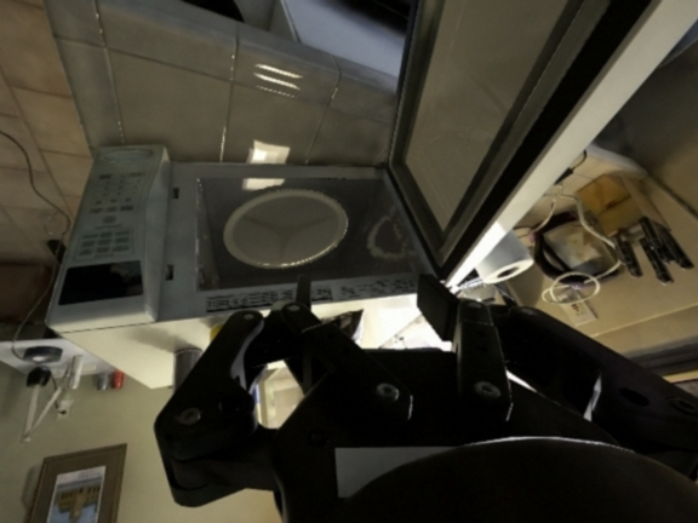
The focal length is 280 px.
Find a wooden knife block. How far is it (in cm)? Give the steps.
Position in the image: (617, 214)
Opposite edges: (599, 176), (640, 238)
Size in the image = √((640 - 599)² + (238 - 176)²) = 74 px
Physical size ≈ 19.0 cm
Depth = focal length × physical size / size in the image = 280 × 19.0 / 74 = 71.9 cm
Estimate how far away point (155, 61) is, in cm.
37.7
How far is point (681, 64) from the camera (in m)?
0.78
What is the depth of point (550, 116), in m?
0.21
